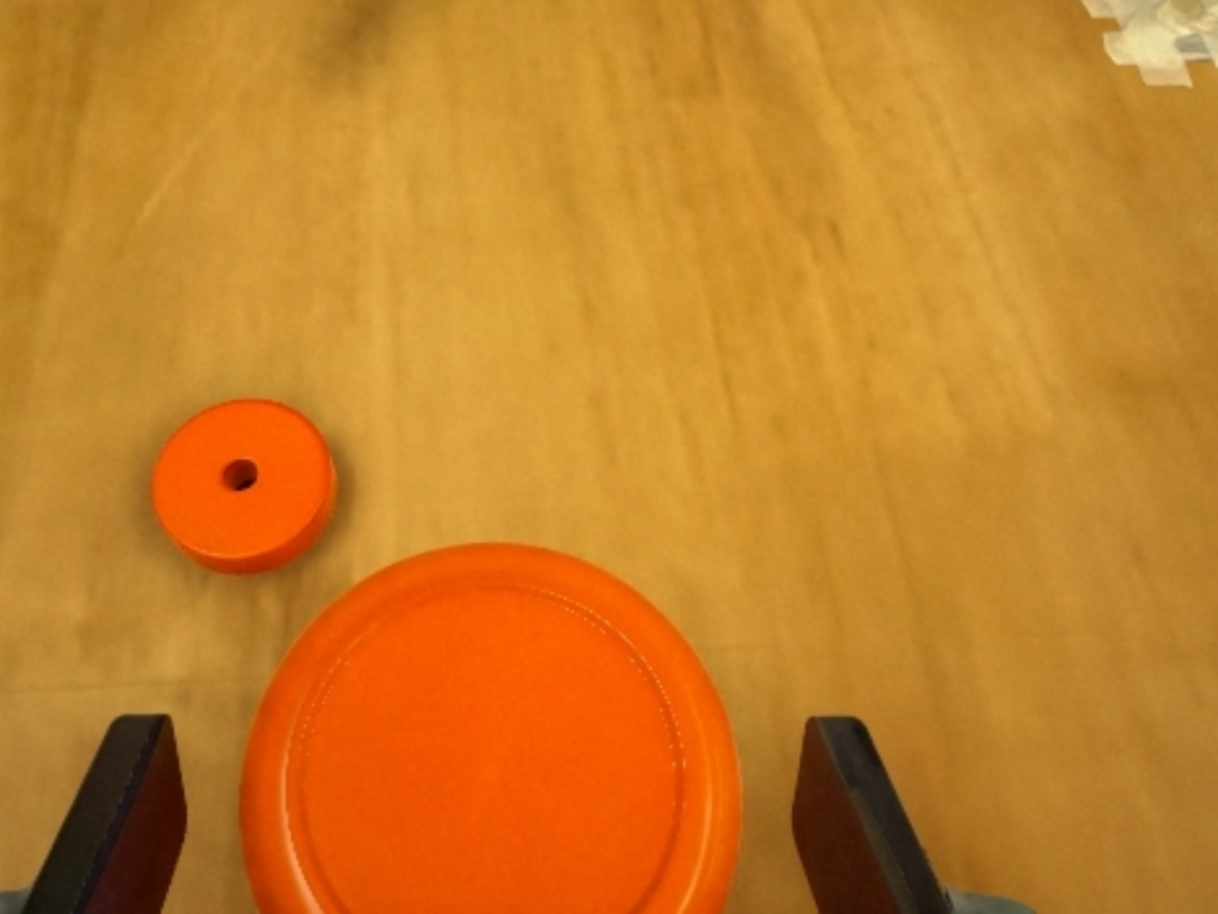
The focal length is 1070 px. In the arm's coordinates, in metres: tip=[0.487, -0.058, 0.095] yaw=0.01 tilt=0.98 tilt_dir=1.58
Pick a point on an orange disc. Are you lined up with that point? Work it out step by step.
Orange disc: pixel (209, 440)
Spot straight below the gripper: (491, 727)
Offset right in the picture: about -0.059 m
Offset up in the picture: about 0.064 m
Picture right, in the arm's axes = (cos(yaw), sin(yaw)) = (cos(0.01), sin(0.01)) = (1.000, 0.010)
Picture up, in the arm's axes = (-sin(yaw), cos(yaw)) = (-0.010, 1.000)
Move = offset right * picture right + offset up * picture up = -0.059 * (1.000, 0.010) + 0.064 * (-0.010, 1.000) = (-0.060, 0.063) m
Goal = tip + move = (0.487, -0.058) + (-0.060, 0.063) = (0.427, 0.005) m
Length of the move = sqrt((-0.060)^2 + 0.063^2) = 0.087 m
Lined up (within 0.02 m)? 0.087 >= 0.02, so no
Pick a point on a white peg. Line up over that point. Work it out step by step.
White peg: pixel (1193, 3)
Spot straight below the gripper: (491, 727)
Offset right in the picture: about 0.192 m
Offset up in the picture: about 0.199 m
Picture right, in the arm's axes = (cos(yaw), sin(yaw)) = (cos(0.01), sin(0.01)) = (1.000, 0.010)
Picture up, in the arm's axes = (-sin(yaw), cos(yaw)) = (-0.010, 1.000)
Move = offset right * picture right + offset up * picture up = 0.192 * (1.000, 0.010) + 0.199 * (-0.010, 1.000) = (0.190, 0.201) m
Goal = tip + move = (0.487, -0.058) + (0.190, 0.201) = (0.677, 0.143) m
Length of the move = sqrt(0.190^2 + 0.201^2) = 0.277 m
Lined up to begin with (within 0.02 m)? 0.277 >= 0.02, so no
